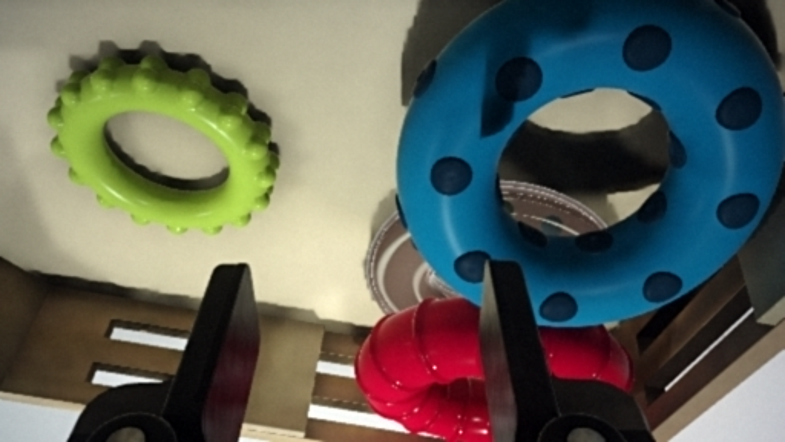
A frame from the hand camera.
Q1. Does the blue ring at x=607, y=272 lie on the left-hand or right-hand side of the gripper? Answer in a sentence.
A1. Horizontally, the blue ring at x=607, y=272 is offset from the gripper to the right.

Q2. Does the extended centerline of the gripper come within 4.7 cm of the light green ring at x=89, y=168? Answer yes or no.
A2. No.

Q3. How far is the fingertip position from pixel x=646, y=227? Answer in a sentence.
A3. From the end effector fingertips to pixel x=646, y=227 it is 8.3 cm.

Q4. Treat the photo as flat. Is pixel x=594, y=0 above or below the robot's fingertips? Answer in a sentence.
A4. In the photo, pixel x=594, y=0 is above the robot's fingertips.

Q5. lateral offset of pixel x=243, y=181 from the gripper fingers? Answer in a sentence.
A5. The TCP must translate sideways to align with pixel x=243, y=181, by 4.0 cm to the left.

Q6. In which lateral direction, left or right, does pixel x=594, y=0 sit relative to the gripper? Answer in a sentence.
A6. Aligning the TCP with pixel x=594, y=0 requires a shift to the right.

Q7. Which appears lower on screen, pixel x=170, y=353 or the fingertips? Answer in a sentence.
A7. In the 2D image, pixel x=170, y=353 appears lower than the fingertips.

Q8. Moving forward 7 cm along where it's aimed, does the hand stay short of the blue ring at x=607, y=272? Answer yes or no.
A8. No.

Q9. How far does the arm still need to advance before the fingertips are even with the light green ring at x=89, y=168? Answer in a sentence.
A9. The gripper's remaining advance to be level with the light green ring at x=89, y=168 is 7.8 cm.

